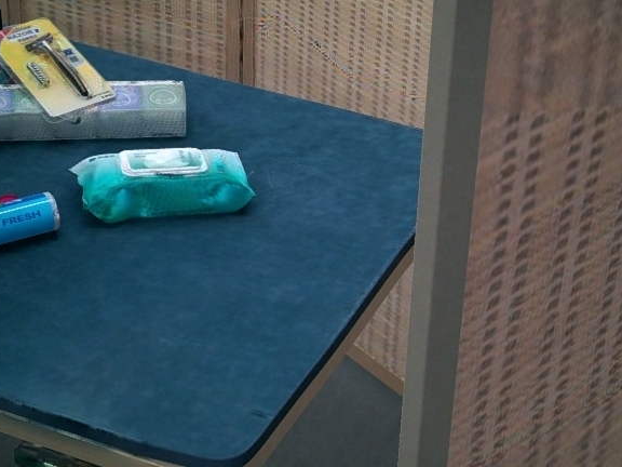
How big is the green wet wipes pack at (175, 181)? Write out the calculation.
True span ≈ 19.4 cm
Endpoints: (83, 190), (246, 175)
Span in the image = √((246 − 83)² + (190 − 175)²) = 164 px
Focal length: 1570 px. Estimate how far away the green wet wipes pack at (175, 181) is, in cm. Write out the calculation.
Depth = focal length × true span ÷ span in the image = 1570 × 19.4 ÷ 164 = 185.7 cm
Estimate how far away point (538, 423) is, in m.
1.02
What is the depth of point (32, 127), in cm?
197.7
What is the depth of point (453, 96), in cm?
77.8
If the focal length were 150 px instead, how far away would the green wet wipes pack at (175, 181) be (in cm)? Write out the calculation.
Depth = focal length × true span ÷ span in the image = 150 × 19.4 ÷ 164 = 17.7 cm
